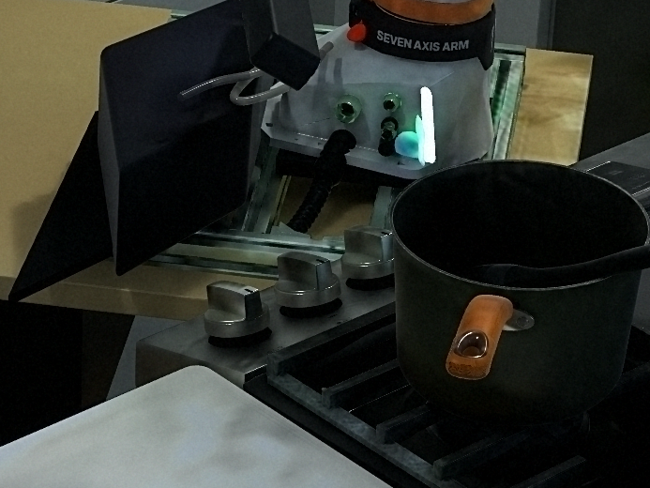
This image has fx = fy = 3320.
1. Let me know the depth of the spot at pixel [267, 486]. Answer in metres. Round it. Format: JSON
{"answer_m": 2.4}
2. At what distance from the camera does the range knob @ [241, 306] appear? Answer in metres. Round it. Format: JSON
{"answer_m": 2.6}
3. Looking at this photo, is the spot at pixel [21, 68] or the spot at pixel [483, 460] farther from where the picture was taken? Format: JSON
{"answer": "spot at pixel [21, 68]"}
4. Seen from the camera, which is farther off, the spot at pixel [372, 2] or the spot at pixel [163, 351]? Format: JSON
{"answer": "spot at pixel [372, 2]"}
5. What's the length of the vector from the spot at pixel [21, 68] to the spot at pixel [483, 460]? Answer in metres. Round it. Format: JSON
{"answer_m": 1.1}
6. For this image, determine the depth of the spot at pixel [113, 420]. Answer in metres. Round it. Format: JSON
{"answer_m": 2.5}
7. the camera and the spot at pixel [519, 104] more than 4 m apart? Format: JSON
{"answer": false}
